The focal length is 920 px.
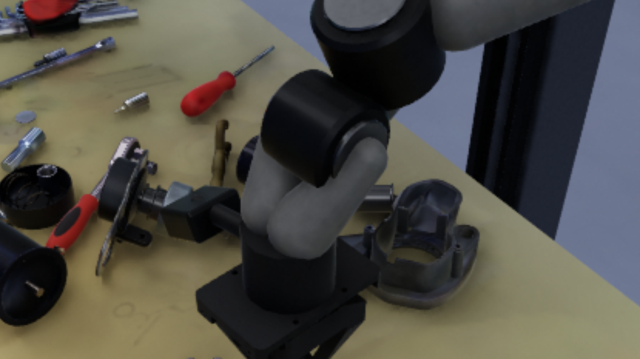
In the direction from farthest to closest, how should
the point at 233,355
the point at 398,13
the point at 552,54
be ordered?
1. the point at 552,54
2. the point at 233,355
3. the point at 398,13

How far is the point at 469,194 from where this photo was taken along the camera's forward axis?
83.9 cm

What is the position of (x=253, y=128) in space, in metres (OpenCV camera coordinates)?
(-0.066, -0.050, 0.918)

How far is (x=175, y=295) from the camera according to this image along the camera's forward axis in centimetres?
73.7

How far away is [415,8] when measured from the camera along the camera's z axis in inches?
18.73

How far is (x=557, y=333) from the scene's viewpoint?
2.320 feet

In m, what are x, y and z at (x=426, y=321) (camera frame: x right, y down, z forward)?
(0.084, 0.112, 0.716)

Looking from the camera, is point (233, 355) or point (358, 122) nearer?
point (358, 122)

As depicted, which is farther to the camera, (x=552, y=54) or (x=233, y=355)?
(x=552, y=54)

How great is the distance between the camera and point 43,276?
709 mm

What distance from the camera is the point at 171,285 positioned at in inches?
29.32

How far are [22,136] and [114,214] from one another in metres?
0.205

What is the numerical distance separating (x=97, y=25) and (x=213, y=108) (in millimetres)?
223

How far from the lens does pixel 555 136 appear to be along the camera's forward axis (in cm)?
119.2

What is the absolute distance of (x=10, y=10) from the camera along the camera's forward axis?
1.079 m

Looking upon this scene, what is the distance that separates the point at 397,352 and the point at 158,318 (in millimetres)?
190

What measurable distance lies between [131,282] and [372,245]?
0.200 metres
